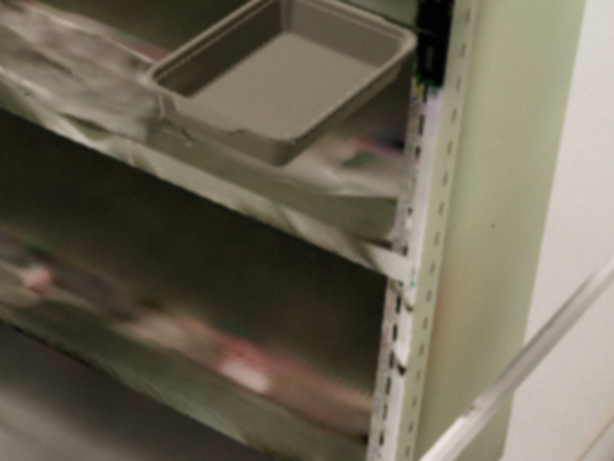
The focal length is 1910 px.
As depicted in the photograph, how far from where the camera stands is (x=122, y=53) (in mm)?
2395

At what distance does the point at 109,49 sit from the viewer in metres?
2.40

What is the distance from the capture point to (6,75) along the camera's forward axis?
7.743 ft

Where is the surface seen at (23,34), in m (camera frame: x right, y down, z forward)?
(-0.358, -0.247, 2.406)

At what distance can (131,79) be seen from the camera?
2361 mm

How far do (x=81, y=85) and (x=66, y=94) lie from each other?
0.093 ft

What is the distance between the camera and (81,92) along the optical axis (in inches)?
92.07

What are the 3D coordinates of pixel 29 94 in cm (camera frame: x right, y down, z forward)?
(-34.0, -16.6, 233.2)

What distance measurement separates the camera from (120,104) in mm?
2325

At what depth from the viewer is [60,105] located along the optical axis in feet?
7.59

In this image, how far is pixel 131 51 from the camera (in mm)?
2406
